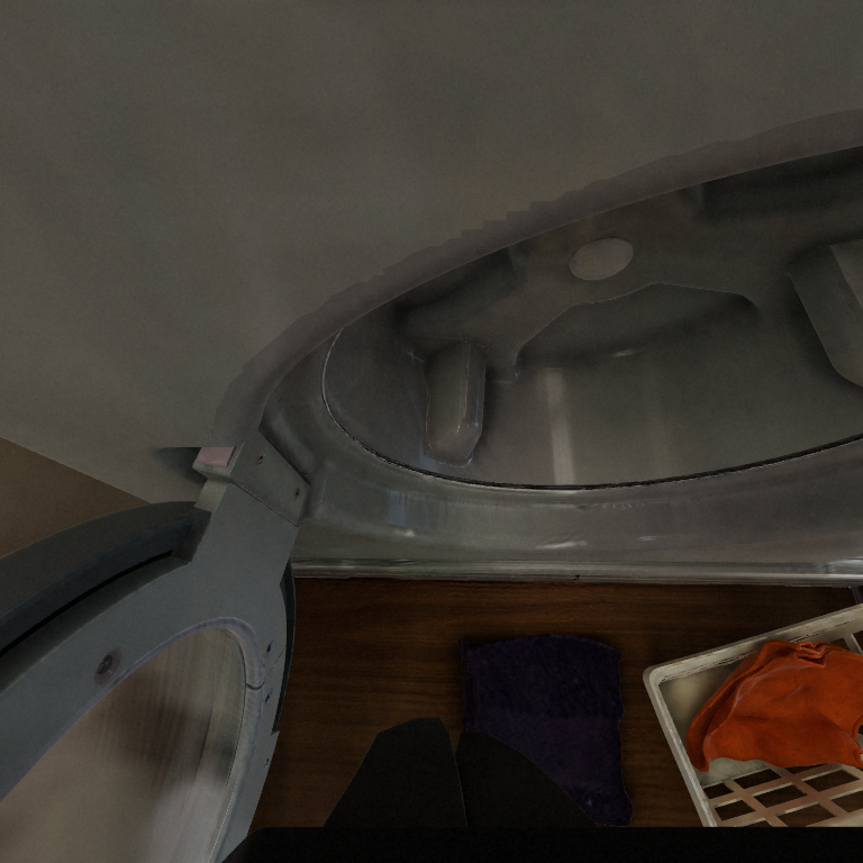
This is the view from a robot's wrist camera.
The side of the gripper that the orange cloth at pixel (759, 705) is on is the right.
The axial distance from the jaws to the orange cloth at pixel (759, 705) is 23.1 centimeters.
Relative to the jaws and in their own frame, point (826, 312) is 16.5 centimeters to the right, 10.7 centimeters up and 11.5 centimeters forward.
